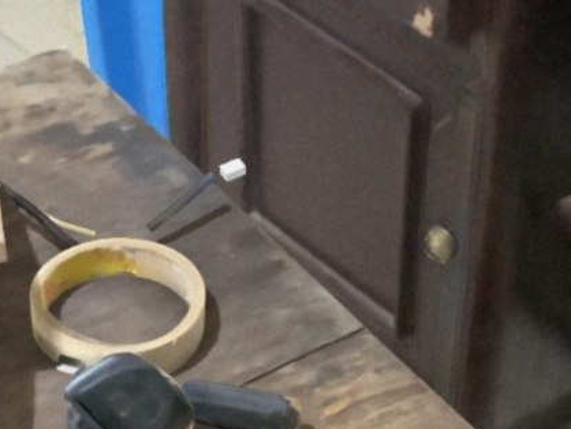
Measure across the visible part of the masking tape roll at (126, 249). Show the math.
Actual size: about 8.8 cm
Edge pixels: (30, 293), (204, 312)
Size in pixels = sqrt((204 - 30)^2 + (312 - 293)^2) = 175 px
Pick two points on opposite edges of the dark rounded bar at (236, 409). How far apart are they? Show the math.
Actual size: about 5.5 cm
Edge pixels: (188, 400), (301, 422)
Size in pixels = sqrt((301 - 188)^2 + (422 - 400)^2) = 115 px
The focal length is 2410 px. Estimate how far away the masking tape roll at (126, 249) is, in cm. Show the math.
Distance = focal length * actual size / size in pixels = 2410 * 8.8 / 175 = 121.2 cm
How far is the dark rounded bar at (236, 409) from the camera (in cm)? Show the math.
Distance = focal length * actual size / size in pixels = 2410 * 5.5 / 115 = 115.3 cm
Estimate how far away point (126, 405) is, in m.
1.134
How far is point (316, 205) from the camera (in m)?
1.725
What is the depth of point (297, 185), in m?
1.733
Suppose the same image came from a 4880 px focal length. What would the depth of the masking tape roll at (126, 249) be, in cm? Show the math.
Distance = focal length * actual size / size in pixels = 4880 * 8.8 / 175 = 245.4 cm
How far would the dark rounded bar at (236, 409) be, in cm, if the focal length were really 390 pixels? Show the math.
Distance = focal length * actual size / size in pixels = 390 * 5.5 / 115 = 18.7 cm
